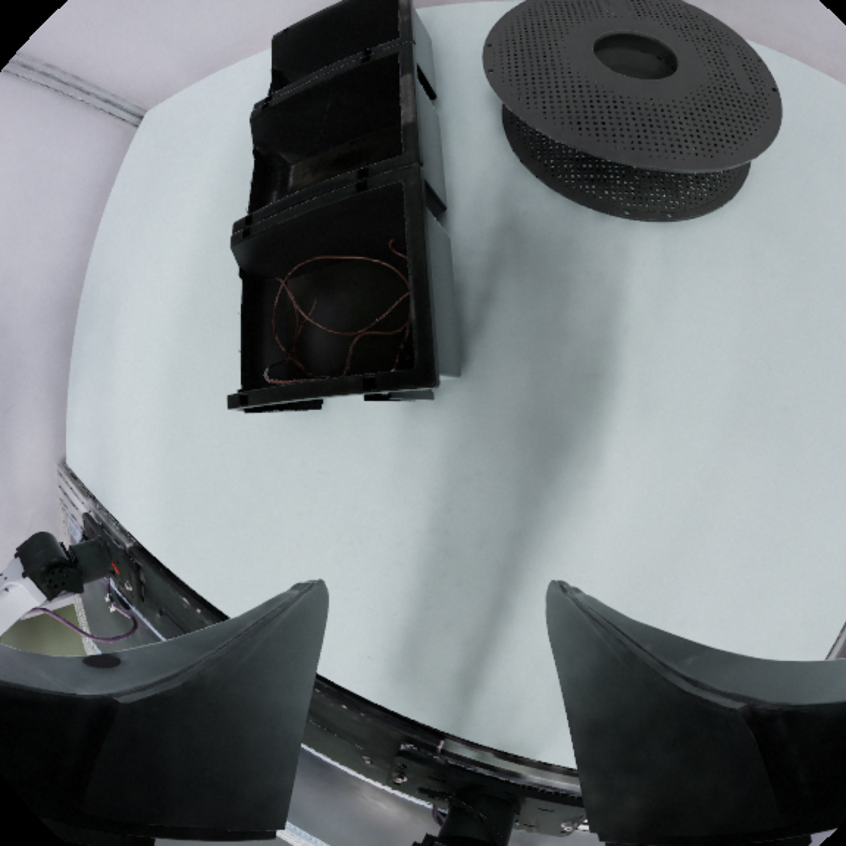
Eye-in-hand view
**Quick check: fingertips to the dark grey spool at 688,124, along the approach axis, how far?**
Something like 15.1 centimeters.

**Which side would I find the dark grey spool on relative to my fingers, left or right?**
Looks like right.

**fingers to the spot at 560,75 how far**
The gap is 26.8 centimeters.

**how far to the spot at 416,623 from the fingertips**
Estimated at 20.7 centimeters.

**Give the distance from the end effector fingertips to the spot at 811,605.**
The fingertips are 30.7 centimeters from the spot at 811,605.

